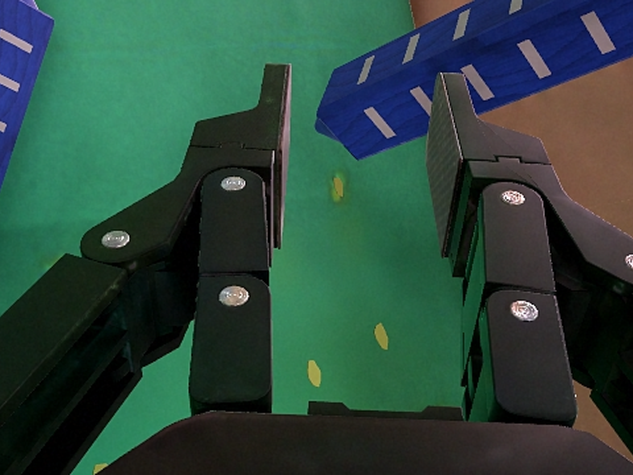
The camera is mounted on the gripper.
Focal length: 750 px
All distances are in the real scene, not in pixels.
(1) Distance from point x=268, y=429 to point x=137, y=3?
Solution: 0.266 m
(2) Distance from point x=181, y=454 to point x=602, y=137?
Solution: 0.357 m
(3) Distance from point x=540, y=223 to point x=110, y=446?
Solution: 0.201 m
(4) What's the range from the camera to point x=110, y=446?
Solution: 0.267 m
(5) Depth of point x=268, y=429 from the viewer?
Solution: 0.080 m
